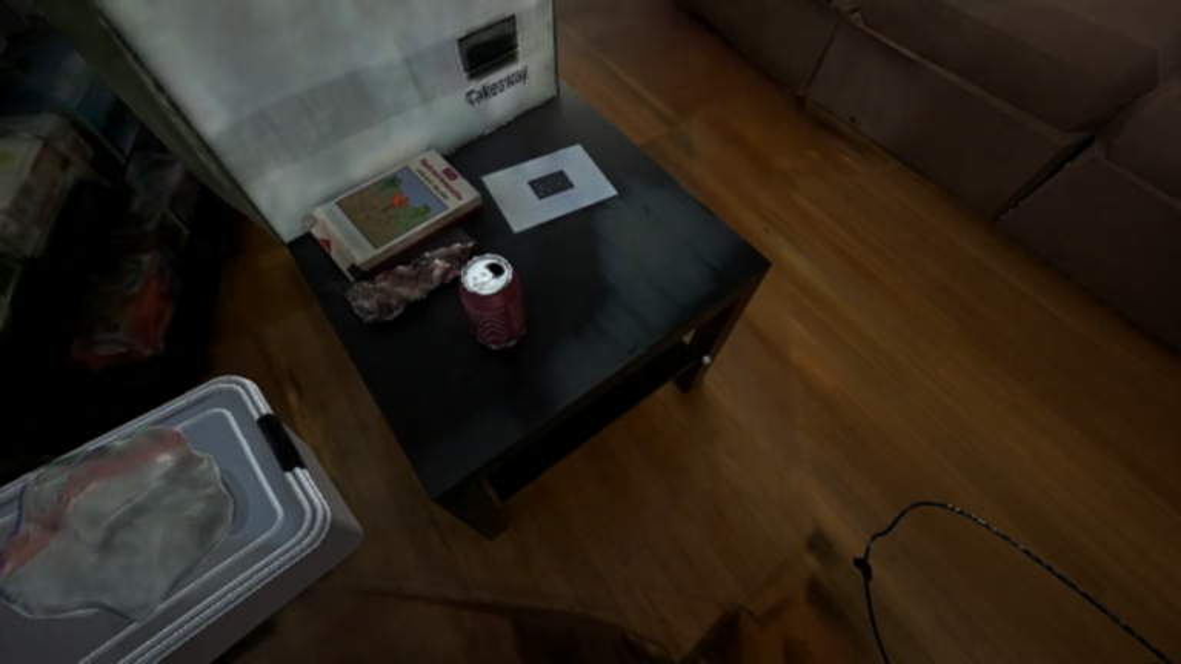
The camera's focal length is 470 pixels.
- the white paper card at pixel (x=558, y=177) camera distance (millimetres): 757
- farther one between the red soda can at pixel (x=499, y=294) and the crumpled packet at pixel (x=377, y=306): crumpled packet
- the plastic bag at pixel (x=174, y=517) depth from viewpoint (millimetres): 596
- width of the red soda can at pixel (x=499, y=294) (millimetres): 61
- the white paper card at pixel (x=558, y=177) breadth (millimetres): 177
